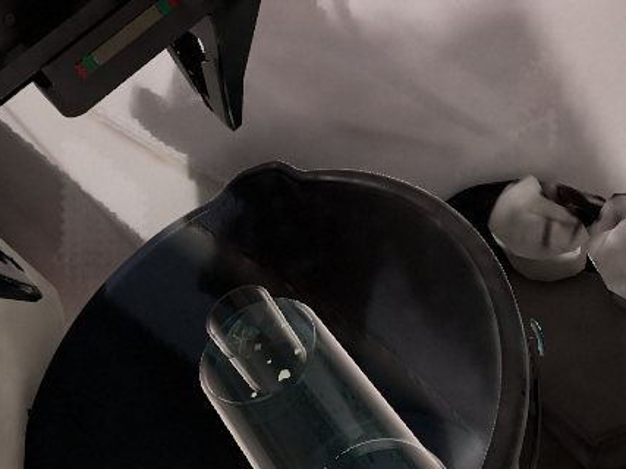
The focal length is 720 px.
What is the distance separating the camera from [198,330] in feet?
1.54

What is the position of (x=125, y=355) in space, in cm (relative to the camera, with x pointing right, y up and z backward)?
(-11.4, -7.3, -43.5)

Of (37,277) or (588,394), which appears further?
(588,394)

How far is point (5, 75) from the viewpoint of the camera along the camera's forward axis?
18.1 cm

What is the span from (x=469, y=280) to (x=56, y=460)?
23.4 cm

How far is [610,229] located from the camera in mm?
516

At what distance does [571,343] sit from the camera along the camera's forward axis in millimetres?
520

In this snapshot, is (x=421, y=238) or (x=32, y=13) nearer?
(x=32, y=13)

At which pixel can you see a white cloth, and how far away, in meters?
(532,246), 0.523 meters

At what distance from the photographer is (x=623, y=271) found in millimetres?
488

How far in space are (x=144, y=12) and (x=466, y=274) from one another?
0.720 ft

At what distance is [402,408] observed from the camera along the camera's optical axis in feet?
1.87

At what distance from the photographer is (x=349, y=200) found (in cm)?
40.9

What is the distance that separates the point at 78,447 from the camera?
39.5cm

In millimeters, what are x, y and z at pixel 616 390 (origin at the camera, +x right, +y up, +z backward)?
(204, -105, -489)

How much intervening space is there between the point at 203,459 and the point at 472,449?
201 millimetres

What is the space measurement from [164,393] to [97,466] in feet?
0.23

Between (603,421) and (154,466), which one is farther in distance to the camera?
(603,421)
